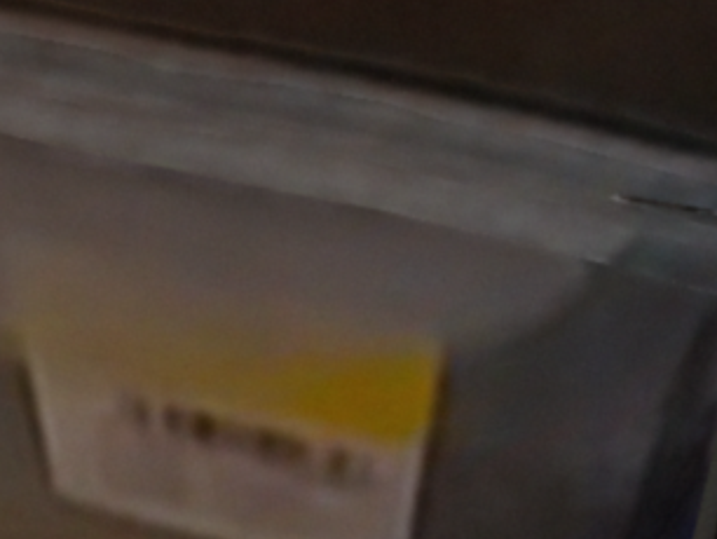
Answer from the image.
Could you figure out which of the spot at x=584, y=144 and the spot at x=45, y=462 is farther away?
Answer: the spot at x=45, y=462
Let me check the distance from the spot at x=106, y=240 to the spot at x=155, y=62. Measure in centimetres.
Answer: 3.4 centimetres
Depth reading at the spot at x=106, y=240 in centimetres?
Answer: 20.6 centimetres
How far is the spot at x=45, y=462 located from the spot at x=272, y=406 in centimetres?
Answer: 4.7 centimetres
